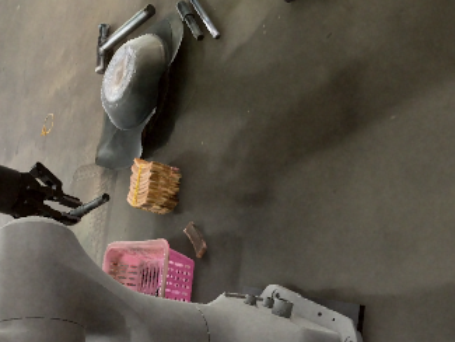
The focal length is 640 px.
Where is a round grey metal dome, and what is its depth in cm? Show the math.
Location: (142, 67)
Edge pixels: (119, 128), (145, 35)
Apparent span = √((145 - 119)² + (128 - 35)²) = 97 px
Real span ≈ 19.4 cm
Depth = focal length · real span / apparent span = 640 · 19.4 / 97 = 128.0 cm
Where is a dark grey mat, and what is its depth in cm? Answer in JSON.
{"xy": [123, 146], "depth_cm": 130.3}
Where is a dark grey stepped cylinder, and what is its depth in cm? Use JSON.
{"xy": [98, 202], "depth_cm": 104.7}
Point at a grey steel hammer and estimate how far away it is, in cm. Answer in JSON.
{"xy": [128, 30], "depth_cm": 137.5}
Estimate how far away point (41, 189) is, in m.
1.064
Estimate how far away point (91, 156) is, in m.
1.436
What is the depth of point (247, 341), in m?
0.728
